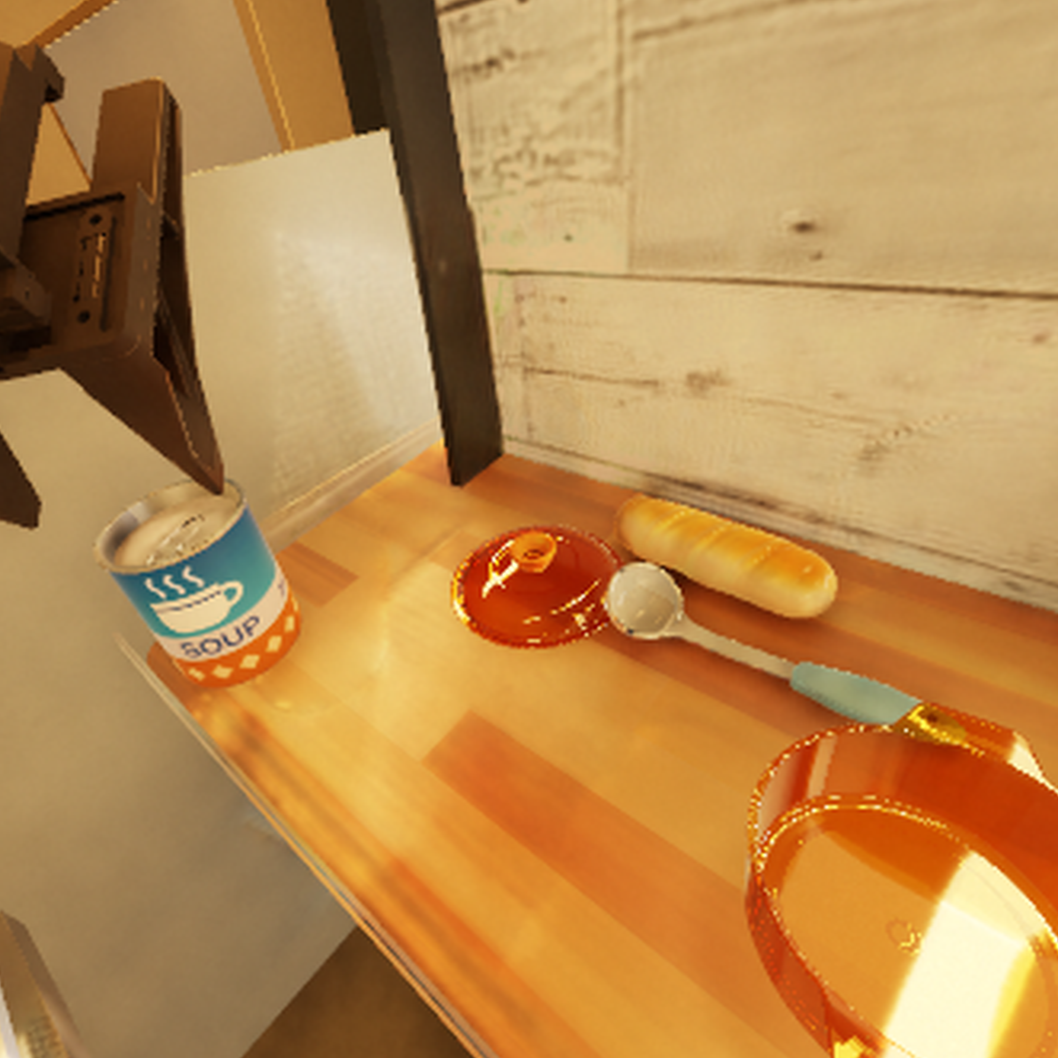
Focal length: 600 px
Give me the direct distance from the grey spoon located at column 640, row 605 to the transparent amber bowl located at column 880, row 851. [meters] 0.119 metres
Which has the lower depth value, the transparent amber bowl or the soup can? the transparent amber bowl
